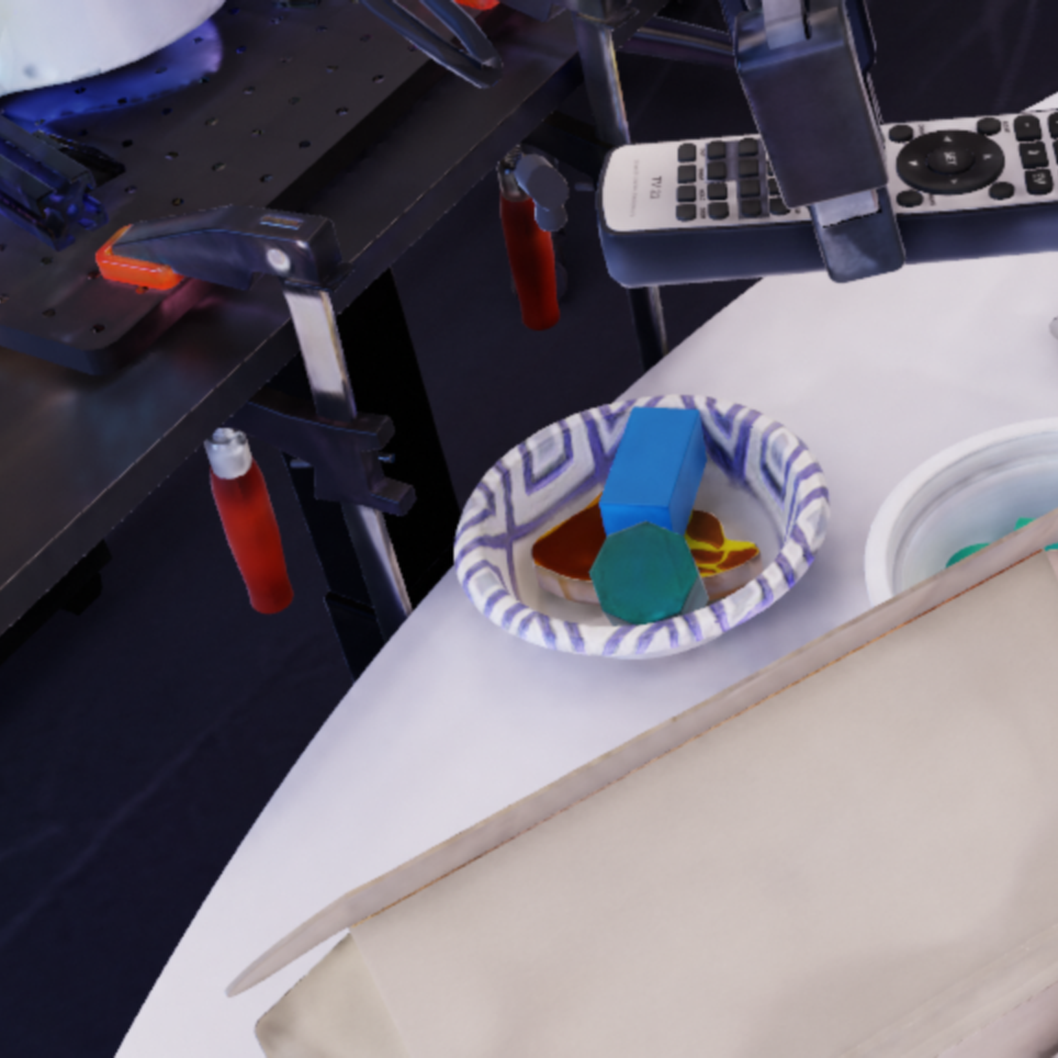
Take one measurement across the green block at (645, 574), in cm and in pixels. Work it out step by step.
Physical span ≈ 3.9 cm
Endpoints: (596, 593), (692, 557)
Apparent span = √((692 − 596)² + (593 − 557)²) = 103 px
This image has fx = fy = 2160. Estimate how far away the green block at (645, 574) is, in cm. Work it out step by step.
Distance = focal length × physical span / apparent span = 2160 × 3.9 / 103 = 81.8 cm
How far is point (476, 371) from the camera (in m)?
2.235
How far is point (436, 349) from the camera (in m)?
2.272
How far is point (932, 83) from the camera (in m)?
2.510
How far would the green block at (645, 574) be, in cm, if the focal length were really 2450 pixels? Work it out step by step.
Distance = focal length × physical span / apparent span = 2450 × 3.9 / 103 = 92.8 cm
